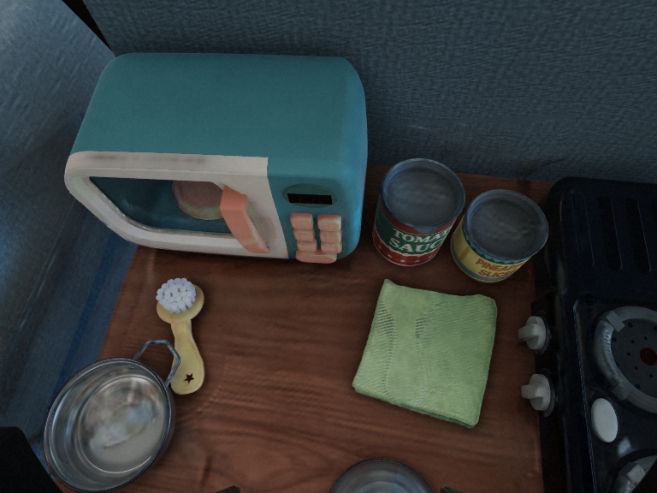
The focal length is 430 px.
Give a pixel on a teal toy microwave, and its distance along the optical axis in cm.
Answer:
[262, 181], 28.7 cm

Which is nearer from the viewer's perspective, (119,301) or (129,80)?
(129,80)

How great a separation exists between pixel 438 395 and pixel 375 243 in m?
0.15

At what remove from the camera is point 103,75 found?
32.6cm

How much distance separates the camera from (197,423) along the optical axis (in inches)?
14.24

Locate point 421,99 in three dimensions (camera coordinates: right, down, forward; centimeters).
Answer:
(8.1, -12.7, 37.6)

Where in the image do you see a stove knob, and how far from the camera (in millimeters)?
(537,387), 339 millimeters

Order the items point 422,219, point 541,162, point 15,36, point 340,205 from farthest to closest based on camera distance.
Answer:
point 15,36 > point 541,162 > point 422,219 > point 340,205

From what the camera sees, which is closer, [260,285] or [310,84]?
[310,84]

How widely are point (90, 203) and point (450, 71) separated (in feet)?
1.00

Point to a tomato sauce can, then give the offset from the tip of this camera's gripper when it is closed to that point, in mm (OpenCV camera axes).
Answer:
(429,186), offset (81, -135, 218)

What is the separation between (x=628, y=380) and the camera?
32.9cm

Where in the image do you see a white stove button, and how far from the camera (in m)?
(602, 411), 0.319 m

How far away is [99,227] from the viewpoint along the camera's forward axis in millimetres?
643

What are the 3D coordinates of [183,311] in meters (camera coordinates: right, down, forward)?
(-0.128, 0.057, 0.382)

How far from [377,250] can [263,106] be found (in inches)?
7.18

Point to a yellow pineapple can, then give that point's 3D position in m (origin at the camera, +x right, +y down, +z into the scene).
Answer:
(498,213), at (0.149, -0.029, 0.381)

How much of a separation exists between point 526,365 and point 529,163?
0.661 feet

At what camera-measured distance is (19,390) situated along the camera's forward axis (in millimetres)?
520

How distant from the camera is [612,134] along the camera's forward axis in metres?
0.39

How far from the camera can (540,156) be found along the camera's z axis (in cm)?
42.8

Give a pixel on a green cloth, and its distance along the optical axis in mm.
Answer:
(428, 351), 374 mm

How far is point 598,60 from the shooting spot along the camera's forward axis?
0.32m
